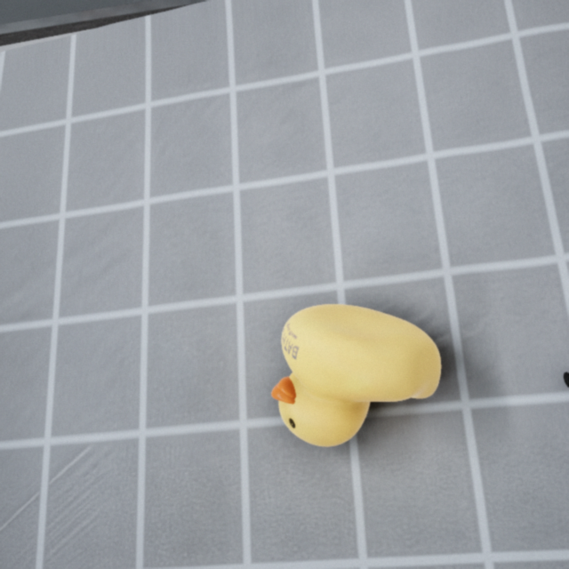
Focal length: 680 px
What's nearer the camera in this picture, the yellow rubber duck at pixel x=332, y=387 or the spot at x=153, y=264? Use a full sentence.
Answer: Comparing the yellow rubber duck at pixel x=332, y=387 and the spot at x=153, y=264, the smaller distance from the camera belongs to the yellow rubber duck at pixel x=332, y=387.
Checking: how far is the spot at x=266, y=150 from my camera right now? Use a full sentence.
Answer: In this image, the depth of the spot at x=266, y=150 is roughly 279 millimetres.
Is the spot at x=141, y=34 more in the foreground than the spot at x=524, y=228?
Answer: nope
